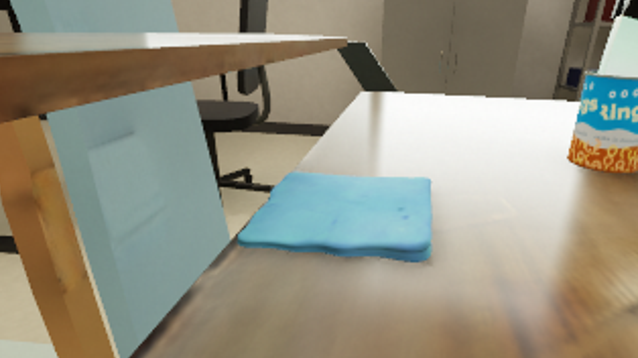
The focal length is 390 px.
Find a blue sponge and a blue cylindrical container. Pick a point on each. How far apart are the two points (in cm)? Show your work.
Blue sponge: pixel (405, 202), depth ≈ 24.5 cm
Blue cylindrical container: pixel (596, 133), depth ≈ 34.5 cm
Gap across the image ≈ 19.1 cm
Depth gap = 34.5 - 24.5 = 10.0 cm
Distance = √(gap across the image² + depth gap²) = √(19.1² + 10.0²) = 21.6 cm
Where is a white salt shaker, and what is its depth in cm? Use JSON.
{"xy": [630, 41], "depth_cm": 32.5}
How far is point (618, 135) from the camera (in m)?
0.336
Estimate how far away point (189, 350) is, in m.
0.140
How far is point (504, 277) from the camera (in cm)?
19.1
